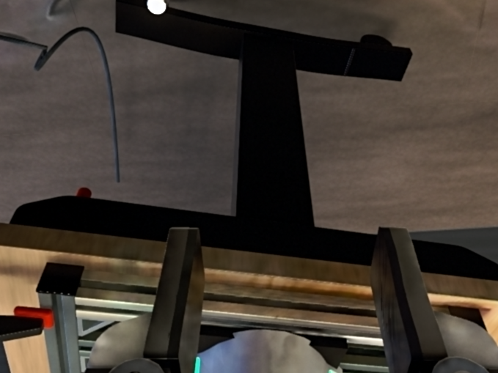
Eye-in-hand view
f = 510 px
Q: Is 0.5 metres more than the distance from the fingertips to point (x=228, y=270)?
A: Yes.
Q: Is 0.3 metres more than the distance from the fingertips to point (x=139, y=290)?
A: No.
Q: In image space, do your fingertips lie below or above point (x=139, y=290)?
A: Above.
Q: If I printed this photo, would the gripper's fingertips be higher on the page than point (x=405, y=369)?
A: Yes.
